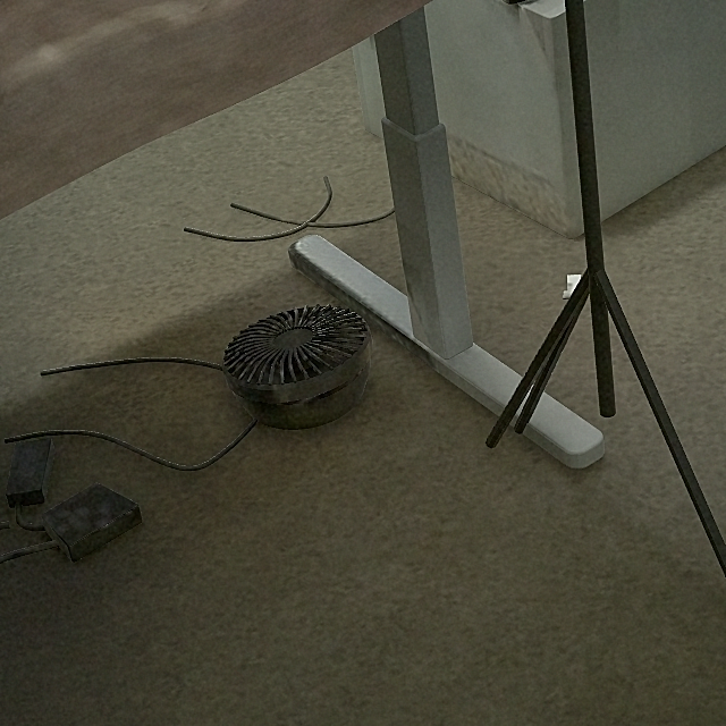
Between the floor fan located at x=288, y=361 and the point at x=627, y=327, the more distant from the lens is the floor fan located at x=288, y=361.
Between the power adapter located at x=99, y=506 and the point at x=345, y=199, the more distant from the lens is the point at x=345, y=199.
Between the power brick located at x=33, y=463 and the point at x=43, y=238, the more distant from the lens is the point at x=43, y=238.
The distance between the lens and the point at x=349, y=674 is 251 centimeters.
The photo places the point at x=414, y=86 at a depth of 265 centimeters.
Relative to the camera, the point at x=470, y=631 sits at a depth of 254 centimeters.
